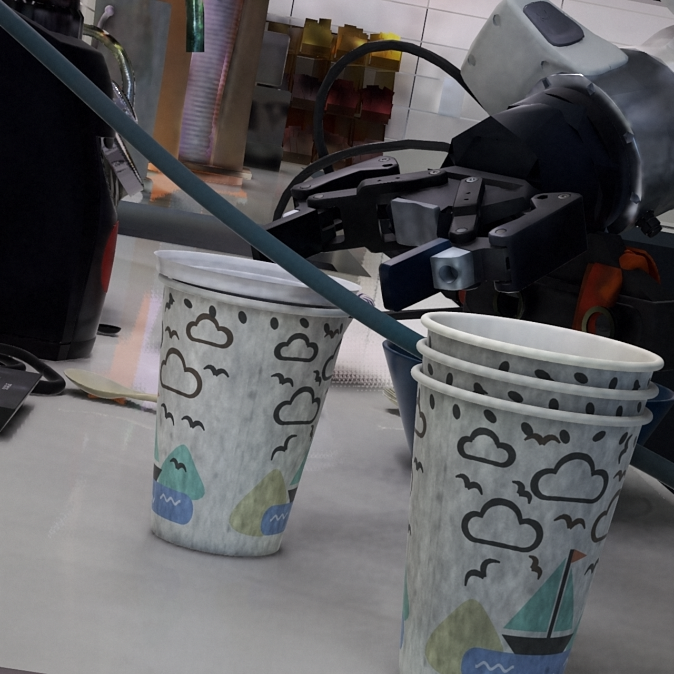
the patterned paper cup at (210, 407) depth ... 83.5 centimeters
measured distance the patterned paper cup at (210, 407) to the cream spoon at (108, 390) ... 37.1 centimeters
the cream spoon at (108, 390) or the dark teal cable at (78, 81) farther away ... the cream spoon
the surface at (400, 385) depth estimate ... 113.1 centimeters
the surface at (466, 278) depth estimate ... 85.3 centimeters
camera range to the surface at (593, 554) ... 69.6 centimeters
